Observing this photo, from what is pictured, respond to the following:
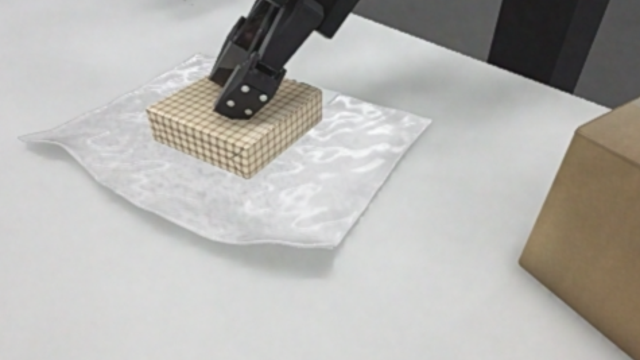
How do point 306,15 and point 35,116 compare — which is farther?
point 35,116

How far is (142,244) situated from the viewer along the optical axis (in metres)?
0.297

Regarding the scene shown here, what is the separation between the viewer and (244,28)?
349 millimetres

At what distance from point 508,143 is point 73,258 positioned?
0.339 metres

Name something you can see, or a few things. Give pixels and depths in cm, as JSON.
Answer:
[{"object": "clear bubble wrap", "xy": [324, 167], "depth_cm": 35.3}]

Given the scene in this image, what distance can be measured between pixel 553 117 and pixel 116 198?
1.245 feet

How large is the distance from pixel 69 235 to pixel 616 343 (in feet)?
1.087

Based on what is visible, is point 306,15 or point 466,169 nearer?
point 306,15

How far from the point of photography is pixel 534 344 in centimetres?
24.1

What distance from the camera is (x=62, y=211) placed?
1.056ft

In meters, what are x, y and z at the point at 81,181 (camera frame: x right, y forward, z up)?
(-0.177, 0.347, -0.001)

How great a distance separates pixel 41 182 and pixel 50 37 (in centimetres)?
29.4

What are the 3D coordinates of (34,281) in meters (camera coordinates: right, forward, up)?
(-0.168, 0.275, -0.060)

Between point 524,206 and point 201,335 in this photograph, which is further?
point 524,206

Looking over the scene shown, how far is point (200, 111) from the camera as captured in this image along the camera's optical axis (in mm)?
357

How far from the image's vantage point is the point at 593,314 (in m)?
0.244

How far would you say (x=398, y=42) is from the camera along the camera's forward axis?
1.814 feet

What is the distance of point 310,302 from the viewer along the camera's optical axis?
0.262 meters
